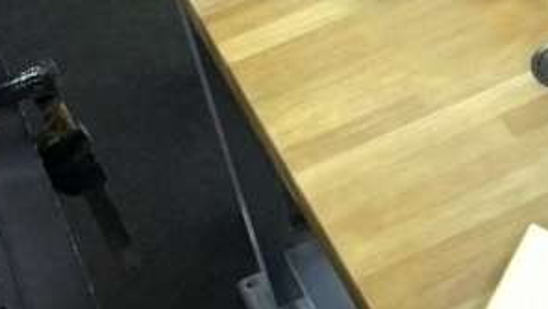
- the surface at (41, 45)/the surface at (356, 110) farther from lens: The surface at (41, 45).
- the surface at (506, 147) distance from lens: 36 inches.
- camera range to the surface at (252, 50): 40 inches.
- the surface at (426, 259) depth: 34 inches.
